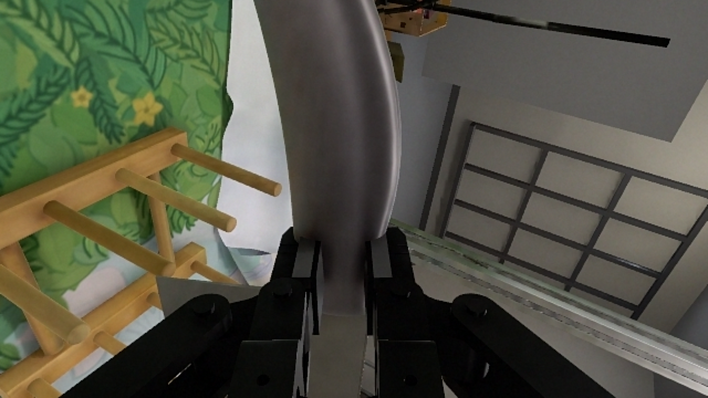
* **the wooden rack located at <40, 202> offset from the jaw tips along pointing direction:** 8.5 cm
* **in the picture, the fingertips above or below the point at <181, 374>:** Above
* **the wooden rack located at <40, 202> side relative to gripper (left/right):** Left
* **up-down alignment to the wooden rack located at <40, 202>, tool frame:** Down by 3.2 cm
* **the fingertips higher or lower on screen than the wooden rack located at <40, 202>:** Lower
